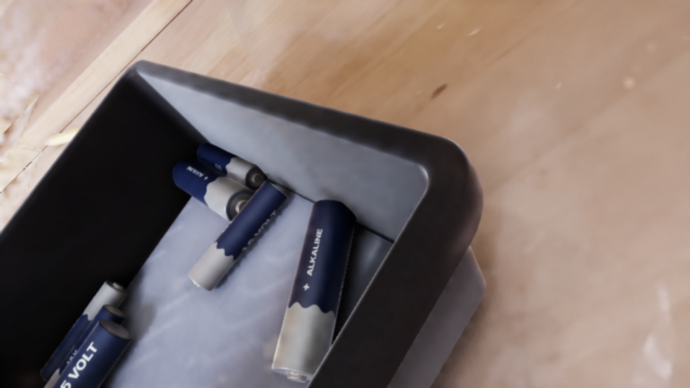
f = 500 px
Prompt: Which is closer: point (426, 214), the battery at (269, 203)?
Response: point (426, 214)

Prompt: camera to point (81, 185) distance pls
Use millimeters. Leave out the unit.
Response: 193

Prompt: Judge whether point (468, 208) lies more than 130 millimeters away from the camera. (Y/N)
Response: N

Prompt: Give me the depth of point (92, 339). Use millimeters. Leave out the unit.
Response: 181

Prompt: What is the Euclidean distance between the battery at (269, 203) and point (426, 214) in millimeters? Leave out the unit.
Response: 102

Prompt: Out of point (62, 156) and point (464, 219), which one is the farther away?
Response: point (62, 156)

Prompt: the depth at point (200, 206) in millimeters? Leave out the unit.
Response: 210

